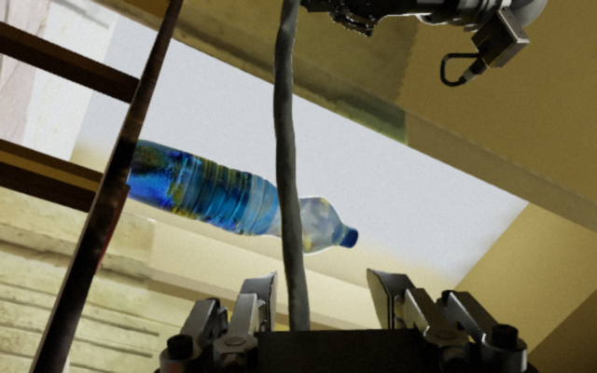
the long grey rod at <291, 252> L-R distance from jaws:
left 1.6 cm
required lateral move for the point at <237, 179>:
left
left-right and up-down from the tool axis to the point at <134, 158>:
left 18.8 cm and up 3.6 cm
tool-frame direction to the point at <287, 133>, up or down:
up
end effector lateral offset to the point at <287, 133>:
left 1.9 cm
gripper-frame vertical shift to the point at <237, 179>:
up 0.9 cm
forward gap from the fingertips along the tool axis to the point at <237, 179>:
34.1 cm
